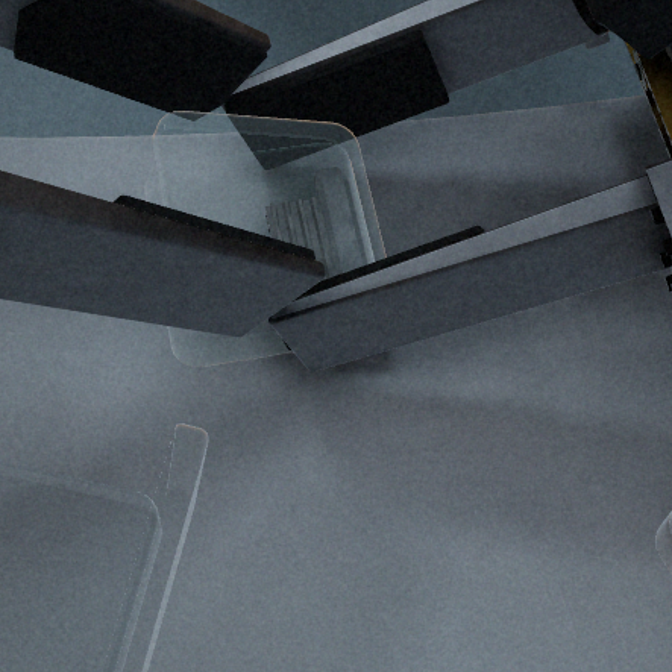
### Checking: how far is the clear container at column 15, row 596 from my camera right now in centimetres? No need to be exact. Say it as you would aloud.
Thirty-two centimetres

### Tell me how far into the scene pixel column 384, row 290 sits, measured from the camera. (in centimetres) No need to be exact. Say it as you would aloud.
Thirty-one centimetres

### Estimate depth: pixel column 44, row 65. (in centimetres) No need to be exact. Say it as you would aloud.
Thirty-two centimetres

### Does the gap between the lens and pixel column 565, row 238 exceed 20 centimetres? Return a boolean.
True

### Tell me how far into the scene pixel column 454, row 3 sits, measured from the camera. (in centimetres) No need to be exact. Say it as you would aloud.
Thirty-four centimetres

